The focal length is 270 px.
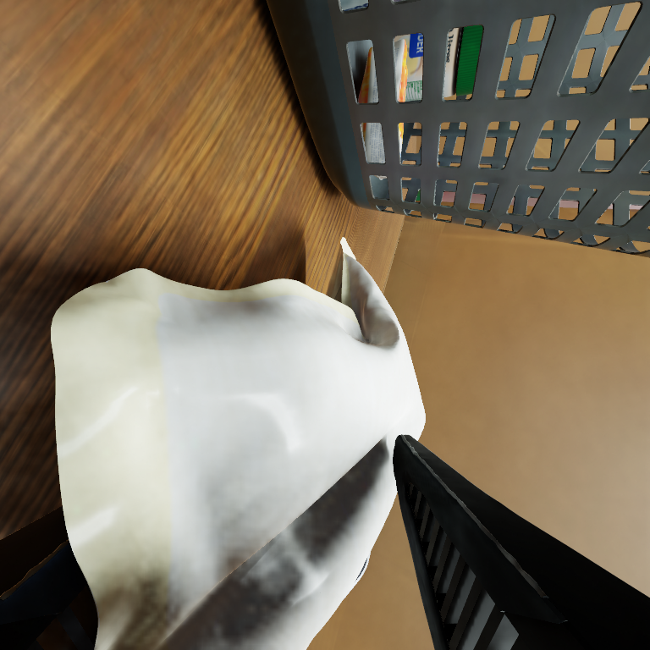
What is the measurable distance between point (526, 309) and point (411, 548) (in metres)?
0.505

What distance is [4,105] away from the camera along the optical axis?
7.0cm

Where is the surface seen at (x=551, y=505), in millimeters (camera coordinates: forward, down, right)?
(359, 240, 301)

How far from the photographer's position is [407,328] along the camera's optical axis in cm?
51.0

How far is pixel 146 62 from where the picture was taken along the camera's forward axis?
0.316ft

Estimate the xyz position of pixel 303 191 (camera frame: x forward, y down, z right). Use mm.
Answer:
(206, -102, -16)

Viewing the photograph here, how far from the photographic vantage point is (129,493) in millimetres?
34

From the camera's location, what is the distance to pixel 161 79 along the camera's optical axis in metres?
0.102

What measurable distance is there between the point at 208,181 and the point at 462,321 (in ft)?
1.546

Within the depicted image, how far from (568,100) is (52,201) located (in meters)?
0.194

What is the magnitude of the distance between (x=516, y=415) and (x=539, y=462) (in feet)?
0.213

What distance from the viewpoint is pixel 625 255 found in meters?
0.446

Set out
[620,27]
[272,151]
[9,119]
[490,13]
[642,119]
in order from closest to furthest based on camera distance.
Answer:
[9,119] < [490,13] < [272,151] < [620,27] < [642,119]

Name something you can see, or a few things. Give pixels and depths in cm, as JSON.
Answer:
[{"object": "gray plastic basket", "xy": [330, 36], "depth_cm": 12.6}]

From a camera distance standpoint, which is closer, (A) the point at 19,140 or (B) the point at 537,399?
(A) the point at 19,140

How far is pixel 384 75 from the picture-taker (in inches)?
5.14

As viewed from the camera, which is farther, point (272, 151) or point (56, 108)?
point (272, 151)

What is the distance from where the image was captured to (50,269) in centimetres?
8.4
